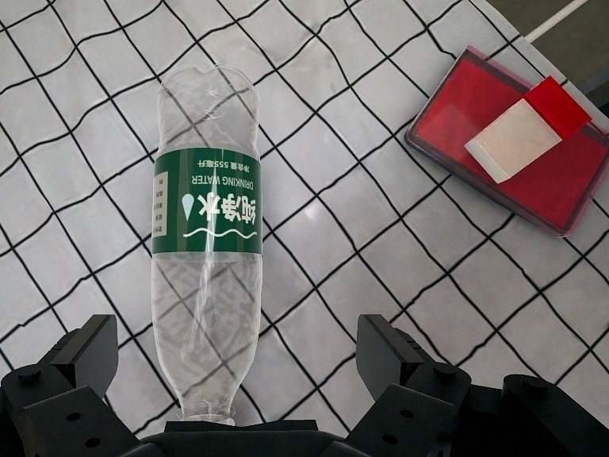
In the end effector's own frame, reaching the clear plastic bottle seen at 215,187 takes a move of 0 inches left, 2 inches up and 3 inches forward.
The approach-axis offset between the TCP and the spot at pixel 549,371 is 3 inches.
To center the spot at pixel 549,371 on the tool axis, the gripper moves 8 inches right and 3 inches down.
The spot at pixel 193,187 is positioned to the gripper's left.
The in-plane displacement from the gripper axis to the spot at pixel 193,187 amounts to 1 inch left and 2 inches up.
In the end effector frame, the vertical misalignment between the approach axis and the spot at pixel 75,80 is 5 inches up.
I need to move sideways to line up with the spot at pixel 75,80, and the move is 4 inches left.
